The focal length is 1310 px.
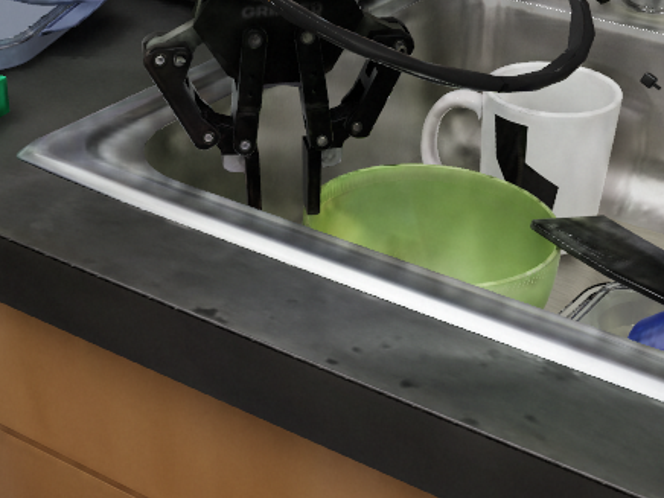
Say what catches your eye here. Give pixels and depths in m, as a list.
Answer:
- black handled utensil (625, 265): 0.689 m

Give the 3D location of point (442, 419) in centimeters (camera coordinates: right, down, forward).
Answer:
(4.2, 6.5, 49.8)

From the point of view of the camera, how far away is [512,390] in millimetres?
511

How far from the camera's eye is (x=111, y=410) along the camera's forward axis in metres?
0.661

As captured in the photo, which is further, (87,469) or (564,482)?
(87,469)

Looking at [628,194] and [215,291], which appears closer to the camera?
[215,291]

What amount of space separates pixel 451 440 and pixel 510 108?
360mm

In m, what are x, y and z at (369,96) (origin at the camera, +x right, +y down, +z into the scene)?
(0.019, -0.077, 0.657)

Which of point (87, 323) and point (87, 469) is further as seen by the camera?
point (87, 469)

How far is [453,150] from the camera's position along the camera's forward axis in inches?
38.49

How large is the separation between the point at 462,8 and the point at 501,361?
0.463 metres

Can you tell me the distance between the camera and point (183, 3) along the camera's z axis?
2.946 ft

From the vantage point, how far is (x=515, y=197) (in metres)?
0.763

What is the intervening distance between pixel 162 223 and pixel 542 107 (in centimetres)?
36.0

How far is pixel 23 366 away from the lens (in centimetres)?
68.9

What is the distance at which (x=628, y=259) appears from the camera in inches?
27.31

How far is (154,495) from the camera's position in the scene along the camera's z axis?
0.670m

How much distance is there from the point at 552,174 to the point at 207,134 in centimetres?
26.5
